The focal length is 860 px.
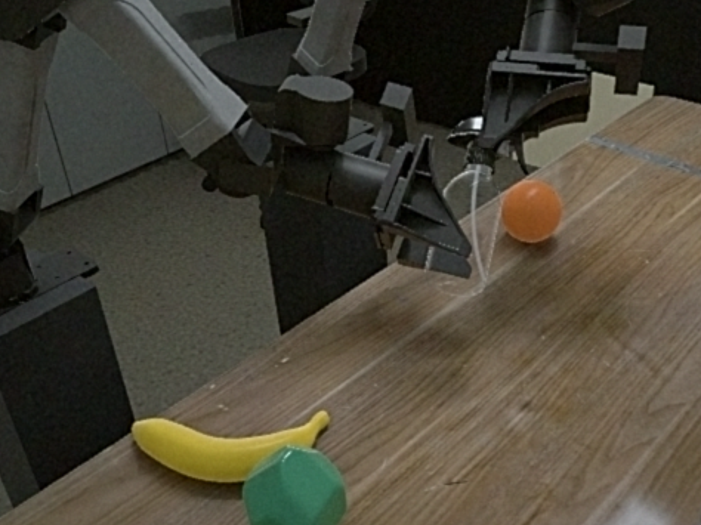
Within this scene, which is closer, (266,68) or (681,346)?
(681,346)

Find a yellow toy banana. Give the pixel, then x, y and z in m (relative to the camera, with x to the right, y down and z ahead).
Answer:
(192, 450), at (-0.133, 0.160, 0.748)

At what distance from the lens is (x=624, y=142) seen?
1255 mm

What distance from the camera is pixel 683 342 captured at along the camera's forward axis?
33.97 inches

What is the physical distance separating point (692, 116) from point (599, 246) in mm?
429

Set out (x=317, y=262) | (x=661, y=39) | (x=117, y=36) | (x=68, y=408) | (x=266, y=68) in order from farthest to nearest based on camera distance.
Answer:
(x=266, y=68) → (x=661, y=39) → (x=317, y=262) → (x=68, y=408) → (x=117, y=36)

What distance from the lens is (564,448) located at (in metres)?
0.756

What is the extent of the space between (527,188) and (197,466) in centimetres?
50.2

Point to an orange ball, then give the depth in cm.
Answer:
(527, 213), 99.9 cm

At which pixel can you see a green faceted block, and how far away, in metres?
[292,487], 0.642 metres

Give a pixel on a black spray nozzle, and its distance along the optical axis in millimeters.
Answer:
(488,157), 848 millimeters

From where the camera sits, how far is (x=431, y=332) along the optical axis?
91.3 centimetres

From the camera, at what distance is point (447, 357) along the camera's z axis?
0.876m

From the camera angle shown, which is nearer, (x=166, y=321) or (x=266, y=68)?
(x=166, y=321)

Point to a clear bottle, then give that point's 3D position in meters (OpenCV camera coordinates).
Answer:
[450, 269], at (0.093, 0.007, 0.796)

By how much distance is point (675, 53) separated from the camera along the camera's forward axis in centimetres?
254.6

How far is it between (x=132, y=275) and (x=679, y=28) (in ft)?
5.934

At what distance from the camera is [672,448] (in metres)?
0.744

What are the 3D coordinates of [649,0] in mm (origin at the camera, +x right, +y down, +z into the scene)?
(903, -790, 2532)

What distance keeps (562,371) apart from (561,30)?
34.6 cm

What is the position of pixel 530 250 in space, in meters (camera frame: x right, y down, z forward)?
(0.218, -0.014, 1.030)

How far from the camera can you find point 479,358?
34.25 inches
